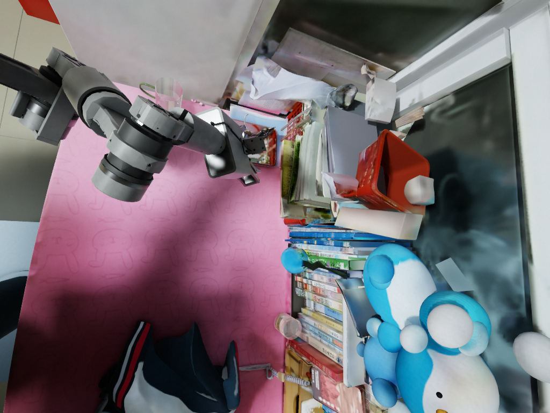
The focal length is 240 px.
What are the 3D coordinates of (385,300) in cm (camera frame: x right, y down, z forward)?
(19.9, 16.9, 44.0)

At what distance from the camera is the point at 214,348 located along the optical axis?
630mm

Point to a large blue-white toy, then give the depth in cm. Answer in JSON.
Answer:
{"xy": [409, 282], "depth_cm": 42.0}

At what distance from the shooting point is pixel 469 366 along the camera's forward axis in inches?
13.96

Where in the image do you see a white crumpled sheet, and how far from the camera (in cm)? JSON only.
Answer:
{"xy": [283, 85], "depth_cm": 59.1}

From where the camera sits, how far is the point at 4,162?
104.9 cm

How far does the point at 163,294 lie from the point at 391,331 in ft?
1.660

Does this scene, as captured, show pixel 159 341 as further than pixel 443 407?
Yes

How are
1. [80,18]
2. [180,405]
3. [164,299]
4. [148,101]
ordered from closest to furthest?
[148,101] < [80,18] < [180,405] < [164,299]

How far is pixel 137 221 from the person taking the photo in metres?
0.589

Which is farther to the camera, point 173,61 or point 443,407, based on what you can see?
point 173,61

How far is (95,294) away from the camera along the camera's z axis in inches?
21.29

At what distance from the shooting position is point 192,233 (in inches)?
25.09

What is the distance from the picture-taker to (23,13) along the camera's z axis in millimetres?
1132

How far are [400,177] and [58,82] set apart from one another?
0.668m

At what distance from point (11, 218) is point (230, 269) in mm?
1075

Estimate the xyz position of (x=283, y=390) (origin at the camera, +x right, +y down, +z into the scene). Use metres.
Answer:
(0.025, 0.523, 0.696)

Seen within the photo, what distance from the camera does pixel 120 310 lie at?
21.90 inches

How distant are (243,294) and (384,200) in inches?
17.43
